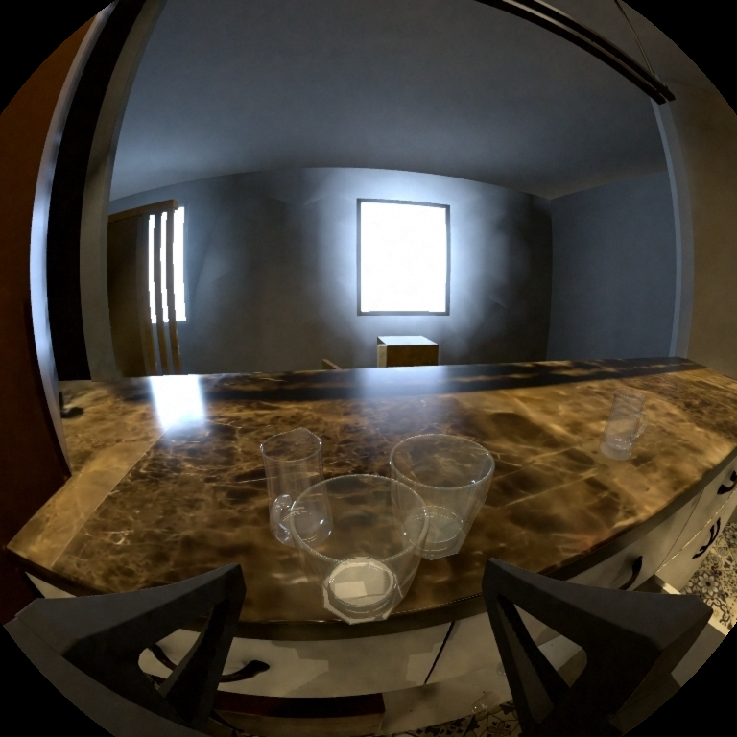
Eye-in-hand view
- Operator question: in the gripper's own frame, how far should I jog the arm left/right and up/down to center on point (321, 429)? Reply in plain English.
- It's 6.7 centimeters left and 2.7 centimeters down.
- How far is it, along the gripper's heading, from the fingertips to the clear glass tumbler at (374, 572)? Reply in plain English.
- Roughly 3.4 centimeters ahead of the tips.
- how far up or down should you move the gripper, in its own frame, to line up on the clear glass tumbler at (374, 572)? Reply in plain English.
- Move 2.3 centimeters down.
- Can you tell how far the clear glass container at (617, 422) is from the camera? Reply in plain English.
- About 30.8 centimeters from the camera.
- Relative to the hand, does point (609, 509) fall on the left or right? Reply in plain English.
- Pretty sure it's right.
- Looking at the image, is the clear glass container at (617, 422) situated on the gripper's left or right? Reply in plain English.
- Right, no doubt.
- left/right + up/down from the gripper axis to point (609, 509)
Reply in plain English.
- Move the gripper 25.4 centimeters right and 7.6 centimeters down.
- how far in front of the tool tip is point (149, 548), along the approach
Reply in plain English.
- Something like 9.7 centimeters.
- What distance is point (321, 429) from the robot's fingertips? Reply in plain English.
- Around 36.2 centimeters to point (321, 429).
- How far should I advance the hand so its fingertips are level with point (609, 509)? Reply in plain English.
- It's 13.6 centimeters.
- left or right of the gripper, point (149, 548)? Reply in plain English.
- Hmm, left.
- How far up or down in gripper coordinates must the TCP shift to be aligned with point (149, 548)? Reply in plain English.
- You'd move 8.6 centimeters down.
